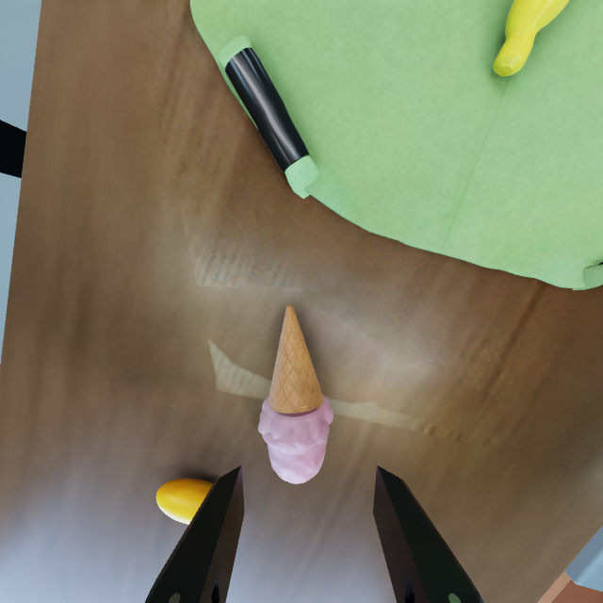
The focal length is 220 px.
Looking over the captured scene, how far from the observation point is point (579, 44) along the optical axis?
0.109 meters

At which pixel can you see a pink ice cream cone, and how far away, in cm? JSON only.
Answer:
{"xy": [293, 424], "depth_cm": 11.1}

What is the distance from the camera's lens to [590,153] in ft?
0.390

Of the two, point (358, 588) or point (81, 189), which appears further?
point (358, 588)

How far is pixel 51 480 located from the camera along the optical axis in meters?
0.160

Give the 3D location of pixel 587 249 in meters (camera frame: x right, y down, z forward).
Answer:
(0.167, -0.031, 0.130)

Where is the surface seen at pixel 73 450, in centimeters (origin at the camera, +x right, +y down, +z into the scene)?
(-15.8, 10.4, 15.5)

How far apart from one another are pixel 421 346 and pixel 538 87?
147 millimetres

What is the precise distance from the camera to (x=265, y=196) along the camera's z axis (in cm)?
12.3

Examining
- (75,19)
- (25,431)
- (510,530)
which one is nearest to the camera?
(75,19)

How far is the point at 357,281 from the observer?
0.438 ft

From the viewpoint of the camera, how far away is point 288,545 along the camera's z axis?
0.581ft

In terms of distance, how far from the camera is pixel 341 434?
0.156 metres

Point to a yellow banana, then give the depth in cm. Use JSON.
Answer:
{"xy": [516, 33], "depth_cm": 9.8}

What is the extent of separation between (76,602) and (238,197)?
351 mm

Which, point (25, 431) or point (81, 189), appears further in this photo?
point (25, 431)

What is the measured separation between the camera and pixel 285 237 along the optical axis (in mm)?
128

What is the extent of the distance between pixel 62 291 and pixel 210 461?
145 mm

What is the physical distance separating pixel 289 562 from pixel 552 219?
12.04 inches
